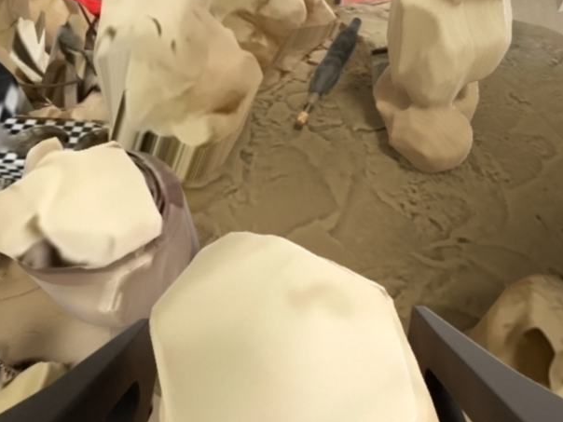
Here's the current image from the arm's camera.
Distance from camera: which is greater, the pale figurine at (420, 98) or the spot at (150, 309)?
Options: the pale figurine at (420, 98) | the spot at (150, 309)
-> the pale figurine at (420, 98)
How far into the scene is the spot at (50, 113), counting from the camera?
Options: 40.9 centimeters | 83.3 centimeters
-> 40.9 centimeters
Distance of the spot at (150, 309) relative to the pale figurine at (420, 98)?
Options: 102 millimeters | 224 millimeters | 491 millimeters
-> 224 millimeters
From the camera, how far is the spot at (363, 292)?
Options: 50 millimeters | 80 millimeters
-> 80 millimeters
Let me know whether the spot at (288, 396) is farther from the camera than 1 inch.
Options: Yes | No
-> Yes
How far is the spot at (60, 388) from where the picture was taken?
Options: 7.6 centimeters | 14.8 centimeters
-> 7.6 centimeters
